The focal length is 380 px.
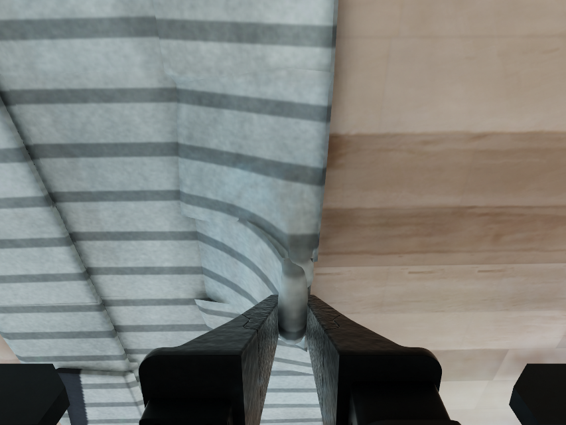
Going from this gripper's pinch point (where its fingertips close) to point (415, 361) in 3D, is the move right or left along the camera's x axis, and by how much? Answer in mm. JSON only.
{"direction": "right", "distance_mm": 32}

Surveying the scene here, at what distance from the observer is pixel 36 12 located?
15.1cm

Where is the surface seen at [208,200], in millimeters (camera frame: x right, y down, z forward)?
(-37, -6, 191)

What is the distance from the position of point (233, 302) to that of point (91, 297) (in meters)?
0.089

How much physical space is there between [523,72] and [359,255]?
126mm

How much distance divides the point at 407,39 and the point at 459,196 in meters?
0.091

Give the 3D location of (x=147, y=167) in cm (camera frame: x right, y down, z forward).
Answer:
(-6.7, -2.2, 18.9)

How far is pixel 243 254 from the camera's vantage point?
0.639ft

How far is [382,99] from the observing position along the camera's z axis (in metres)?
0.174

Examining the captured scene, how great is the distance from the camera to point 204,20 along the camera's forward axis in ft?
0.480

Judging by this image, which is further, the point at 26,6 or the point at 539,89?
the point at 539,89

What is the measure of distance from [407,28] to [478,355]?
0.250 metres

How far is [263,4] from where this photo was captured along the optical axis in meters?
0.138

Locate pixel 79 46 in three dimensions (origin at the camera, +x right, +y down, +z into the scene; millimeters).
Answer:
(-83, -68, 158)

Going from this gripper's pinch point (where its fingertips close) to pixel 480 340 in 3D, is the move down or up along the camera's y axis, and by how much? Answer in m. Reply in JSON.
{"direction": "down", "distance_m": 0.055}

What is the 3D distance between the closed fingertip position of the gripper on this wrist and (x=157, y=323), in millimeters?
123

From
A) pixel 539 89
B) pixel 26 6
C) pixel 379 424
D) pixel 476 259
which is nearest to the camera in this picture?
pixel 379 424

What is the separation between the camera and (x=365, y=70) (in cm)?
16.7

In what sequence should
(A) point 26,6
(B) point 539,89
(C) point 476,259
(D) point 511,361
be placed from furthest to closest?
(D) point 511,361 > (C) point 476,259 > (B) point 539,89 > (A) point 26,6

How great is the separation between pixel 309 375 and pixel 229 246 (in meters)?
0.145

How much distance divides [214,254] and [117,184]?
0.062m

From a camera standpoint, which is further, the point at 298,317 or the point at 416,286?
the point at 416,286

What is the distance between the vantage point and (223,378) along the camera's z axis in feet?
0.348

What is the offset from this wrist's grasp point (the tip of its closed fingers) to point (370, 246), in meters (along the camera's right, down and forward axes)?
(0.048, -0.021, 0.047)

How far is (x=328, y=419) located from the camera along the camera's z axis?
12.4 cm

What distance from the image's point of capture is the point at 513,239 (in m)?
0.222

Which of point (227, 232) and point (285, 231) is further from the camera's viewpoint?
point (227, 232)
